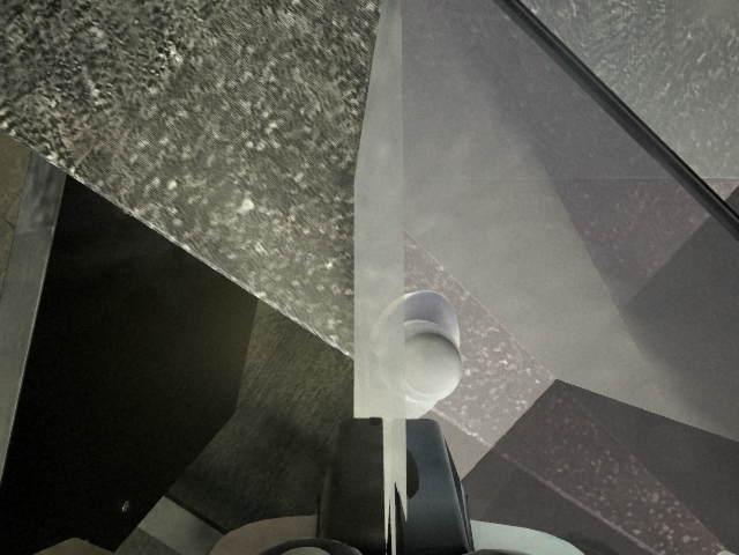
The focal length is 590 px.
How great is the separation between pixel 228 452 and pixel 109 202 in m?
0.859

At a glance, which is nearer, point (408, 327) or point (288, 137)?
point (408, 327)

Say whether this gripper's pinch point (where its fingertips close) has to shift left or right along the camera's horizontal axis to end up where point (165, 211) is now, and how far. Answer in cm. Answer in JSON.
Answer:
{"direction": "left", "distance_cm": 8.9}

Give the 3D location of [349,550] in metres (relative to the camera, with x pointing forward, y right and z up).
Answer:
(0.050, -0.002, -0.023)

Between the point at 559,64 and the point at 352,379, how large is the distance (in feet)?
3.510

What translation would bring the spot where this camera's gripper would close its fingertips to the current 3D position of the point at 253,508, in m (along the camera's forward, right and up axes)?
(1.014, -0.221, -0.400)

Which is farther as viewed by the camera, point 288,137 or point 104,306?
point 104,306

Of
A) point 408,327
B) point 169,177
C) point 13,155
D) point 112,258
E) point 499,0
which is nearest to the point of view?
point 499,0

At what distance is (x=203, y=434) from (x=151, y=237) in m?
0.419

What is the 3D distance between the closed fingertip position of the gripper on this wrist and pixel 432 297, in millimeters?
89

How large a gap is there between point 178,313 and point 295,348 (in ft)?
1.929

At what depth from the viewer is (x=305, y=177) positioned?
0.819ft

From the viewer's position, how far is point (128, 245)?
1.251 feet

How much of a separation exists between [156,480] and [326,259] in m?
0.426

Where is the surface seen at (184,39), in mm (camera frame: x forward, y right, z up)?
(248, -78, 100)

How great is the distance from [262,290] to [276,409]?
902 mm

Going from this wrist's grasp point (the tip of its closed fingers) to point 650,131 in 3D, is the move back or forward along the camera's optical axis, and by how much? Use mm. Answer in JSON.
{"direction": "back", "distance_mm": 28}

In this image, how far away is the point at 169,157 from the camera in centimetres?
24.8

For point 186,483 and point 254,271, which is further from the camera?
point 186,483

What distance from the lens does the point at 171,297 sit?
1.637 ft

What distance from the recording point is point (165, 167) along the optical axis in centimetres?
24.8

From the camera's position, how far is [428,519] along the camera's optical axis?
61mm

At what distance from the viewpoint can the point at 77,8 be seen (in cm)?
24.7

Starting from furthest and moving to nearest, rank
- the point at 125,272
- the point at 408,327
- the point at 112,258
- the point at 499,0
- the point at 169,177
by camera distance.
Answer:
1. the point at 125,272
2. the point at 112,258
3. the point at 169,177
4. the point at 408,327
5. the point at 499,0

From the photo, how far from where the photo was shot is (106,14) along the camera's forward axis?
0.247 meters

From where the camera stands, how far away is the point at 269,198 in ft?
0.818

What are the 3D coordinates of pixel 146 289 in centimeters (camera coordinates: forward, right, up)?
(43.1, -16.4, -0.9)
